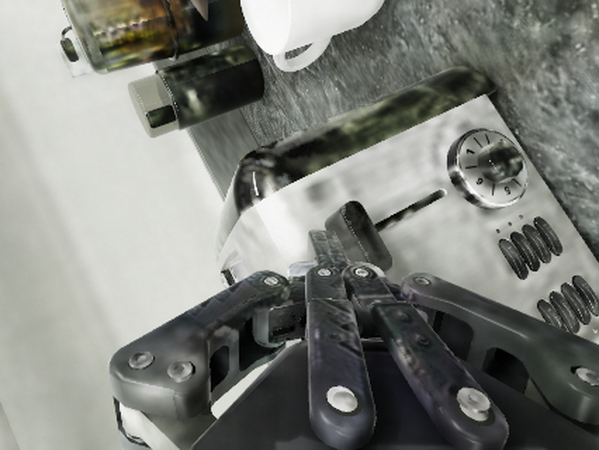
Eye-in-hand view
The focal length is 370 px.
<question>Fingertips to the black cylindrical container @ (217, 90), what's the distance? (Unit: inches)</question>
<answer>15</answer>
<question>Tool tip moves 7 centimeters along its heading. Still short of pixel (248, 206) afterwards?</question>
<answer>No</answer>
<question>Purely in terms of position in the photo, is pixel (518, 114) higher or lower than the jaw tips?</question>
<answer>Higher</answer>
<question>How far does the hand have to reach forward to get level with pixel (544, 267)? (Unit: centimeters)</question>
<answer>3</answer>
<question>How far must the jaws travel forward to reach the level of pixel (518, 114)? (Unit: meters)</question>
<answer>0.09</answer>
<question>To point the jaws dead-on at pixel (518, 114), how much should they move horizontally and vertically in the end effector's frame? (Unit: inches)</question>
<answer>5 to the right, then 2 up</answer>
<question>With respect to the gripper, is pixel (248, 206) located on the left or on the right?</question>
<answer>left</answer>
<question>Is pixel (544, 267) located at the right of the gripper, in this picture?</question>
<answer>Yes</answer>
